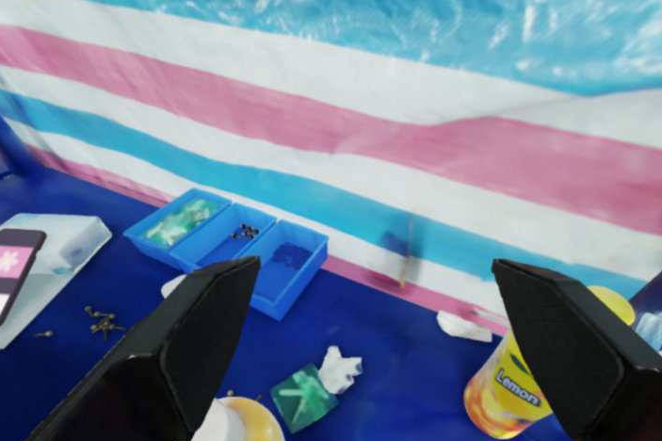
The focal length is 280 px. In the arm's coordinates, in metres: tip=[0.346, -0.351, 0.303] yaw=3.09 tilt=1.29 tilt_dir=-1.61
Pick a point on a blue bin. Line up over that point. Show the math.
Blue bin: at (276, 283)
Going straight down, the gripper lands at: (361, 434)
Error right in the image ≈ -0.130 m
Error up in the image ≈ 0.189 m
Image right, in the arm's axes = (cos(yaw), sin(yaw)) = (cos(3.09), sin(3.09)) = (-0.999, 0.052)
Image up, in the arm's axes = (-sin(yaw), cos(yaw)) = (-0.052, -0.999)
Move = error right × image right + error up × image up = -0.130 × (-0.999, 0.052) + 0.189 × (-0.052, -0.999) = (0.120, -0.196) m
Target = tip + move = (0.346, -0.351) + (0.120, -0.196) = (0.466, -0.547) m
Distance to move = √(0.120² + (-0.196)²) = 0.230 m
Already lined up (within 0.02 m)? 0.230 ≥ 0.02, so no
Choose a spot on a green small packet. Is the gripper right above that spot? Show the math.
Green small packet: at (299, 400)
Going straight down, the gripper lands at: (361, 434)
Error right in the image ≈ -0.068 m
Error up in the image ≈ 0.030 m
Image right, in the arm's axes = (cos(yaw), sin(yaw)) = (cos(3.09), sin(3.09)) = (-0.999, 0.052)
Image up, in the arm's axes = (-sin(yaw), cos(yaw)) = (-0.052, -0.999)
Move = error right × image right + error up × image up = -0.068 × (-0.999, 0.052) + 0.030 × (-0.052, -0.999) = (0.066, -0.034) m
Target = tip + move = (0.346, -0.351) + (0.066, -0.034) = (0.412, -0.385) m
Distance to move = √(0.066² + (-0.034)²) = 0.074 m
Lined up (within 0.02 m)? 0.074 ≥ 0.02, so no
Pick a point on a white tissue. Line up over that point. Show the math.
White tissue: at (476, 330)
Going straight down, the gripper lands at: (361, 434)
Error right in the image ≈ 0.150 m
Error up in the image ≈ 0.113 m
Image right, in the arm's axes = (cos(yaw), sin(yaw)) = (cos(3.09), sin(3.09)) = (-0.999, 0.052)
Image up, in the arm's axes = (-sin(yaw), cos(yaw)) = (-0.052, -0.999)
Move = error right × image right + error up × image up = 0.150 × (-0.999, 0.052) + 0.113 × (-0.052, -0.999) = (-0.156, -0.105) m
Target = tip + move = (0.346, -0.351) + (-0.156, -0.105) = (0.190, -0.456) m
Distance to move = √((-0.156)² + (-0.105)²) = 0.188 m
Already lined up (within 0.02 m)? 0.188 ≥ 0.02, so no
